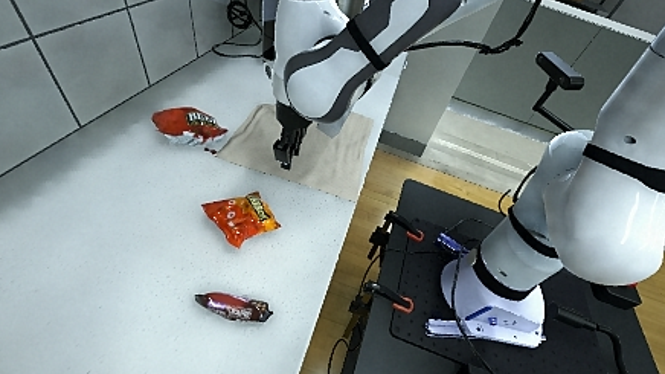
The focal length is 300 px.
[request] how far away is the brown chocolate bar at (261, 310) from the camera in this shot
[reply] Around 47.1 cm.
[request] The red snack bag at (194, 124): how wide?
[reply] 8.9 cm, roughly.
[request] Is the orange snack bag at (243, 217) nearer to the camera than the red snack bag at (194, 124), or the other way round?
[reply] Pretty sure it's the orange snack bag.
